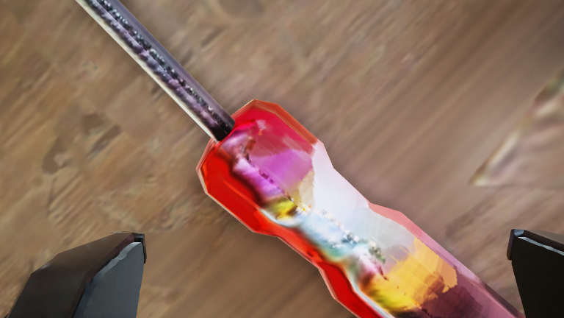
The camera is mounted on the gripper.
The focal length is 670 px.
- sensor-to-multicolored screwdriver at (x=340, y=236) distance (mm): 145
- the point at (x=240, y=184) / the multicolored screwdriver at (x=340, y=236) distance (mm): 25
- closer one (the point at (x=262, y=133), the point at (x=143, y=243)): point at (x=143, y=243)
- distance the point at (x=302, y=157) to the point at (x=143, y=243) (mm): 42
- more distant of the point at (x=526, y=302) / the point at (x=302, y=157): point at (x=302, y=157)
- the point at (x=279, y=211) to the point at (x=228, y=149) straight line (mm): 17
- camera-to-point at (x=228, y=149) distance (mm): 138
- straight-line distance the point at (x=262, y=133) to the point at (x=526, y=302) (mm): 60
